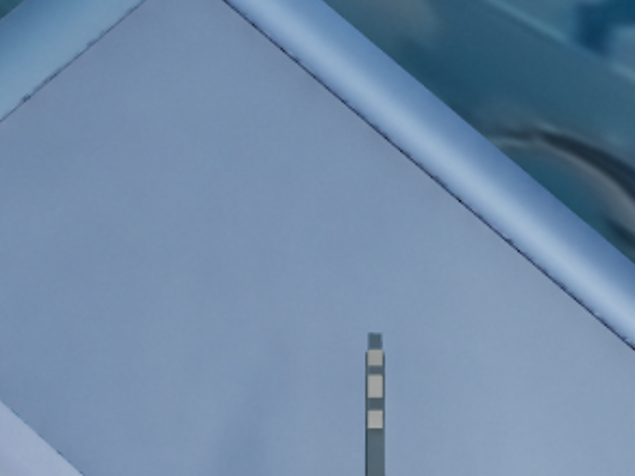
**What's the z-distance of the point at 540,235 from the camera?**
227mm

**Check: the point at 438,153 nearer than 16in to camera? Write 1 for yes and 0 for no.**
1

